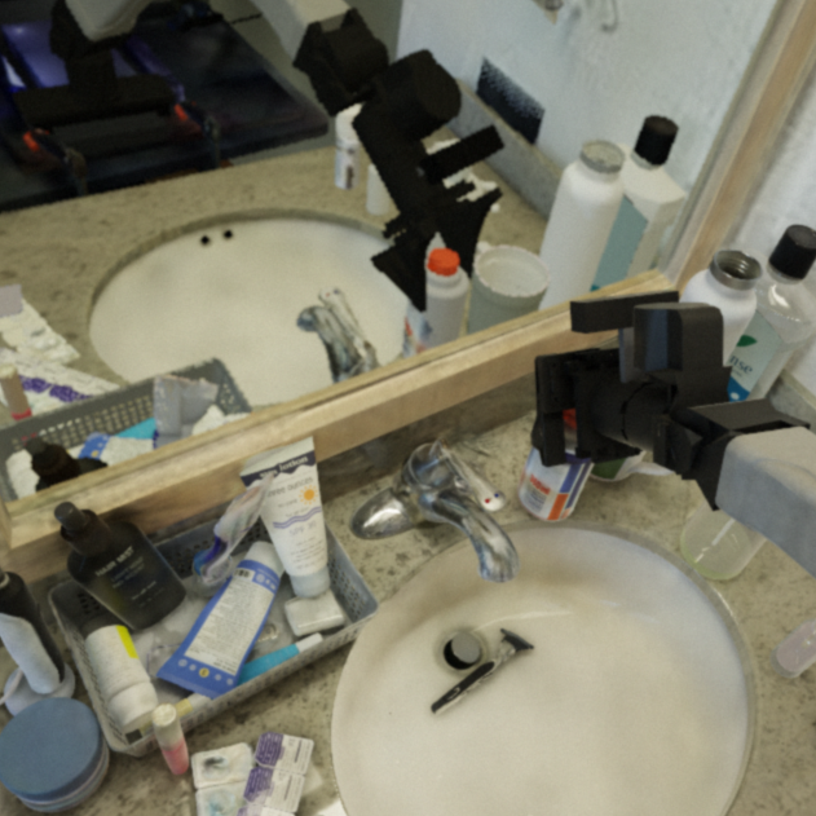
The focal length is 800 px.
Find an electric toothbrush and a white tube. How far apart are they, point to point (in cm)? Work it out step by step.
Electric toothbrush: pixel (43, 675), depth ≈ 61.9 cm
White tube: pixel (292, 488), depth ≈ 70.9 cm
Gap in the image plane ≈ 21.9 cm
Depth gap = 70.9 - 61.9 = 9.0 cm
Total distance = √(gap in the image plane² + depth gap²) = √(21.9² + 9.0²) = 23.7 cm
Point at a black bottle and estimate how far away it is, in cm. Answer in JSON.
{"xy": [127, 583], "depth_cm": 64.6}
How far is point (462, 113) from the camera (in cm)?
57.6
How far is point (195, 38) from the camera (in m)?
0.43
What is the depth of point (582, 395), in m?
0.69
